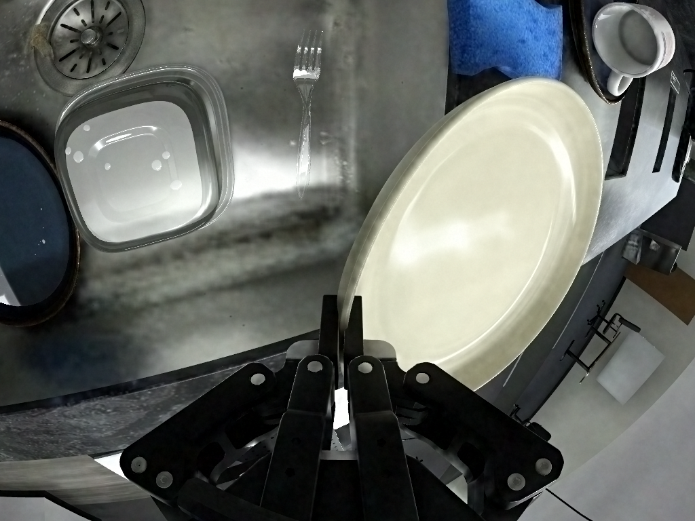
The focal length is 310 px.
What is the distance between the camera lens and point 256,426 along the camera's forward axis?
10.0 cm

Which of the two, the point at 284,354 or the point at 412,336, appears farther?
the point at 284,354

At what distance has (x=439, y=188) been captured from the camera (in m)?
0.141

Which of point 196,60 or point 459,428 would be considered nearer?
point 459,428

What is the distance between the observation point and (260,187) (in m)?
0.312

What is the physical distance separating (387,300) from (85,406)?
0.257 metres

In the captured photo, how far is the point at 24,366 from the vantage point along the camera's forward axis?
189 millimetres

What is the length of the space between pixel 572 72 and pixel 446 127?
0.277 meters

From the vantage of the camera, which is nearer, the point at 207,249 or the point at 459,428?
the point at 459,428

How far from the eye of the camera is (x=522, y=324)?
24.3 centimetres

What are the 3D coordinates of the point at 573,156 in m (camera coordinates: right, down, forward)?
(0.157, -0.072, 0.170)

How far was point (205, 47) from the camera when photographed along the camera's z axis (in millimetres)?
215

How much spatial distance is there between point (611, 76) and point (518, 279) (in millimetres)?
259

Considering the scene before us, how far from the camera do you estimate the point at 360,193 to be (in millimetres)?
341

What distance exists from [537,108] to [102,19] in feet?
1.173

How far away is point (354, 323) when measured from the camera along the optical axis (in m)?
0.121

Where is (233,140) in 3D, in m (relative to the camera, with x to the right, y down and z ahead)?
(-0.109, -0.115, 0.274)
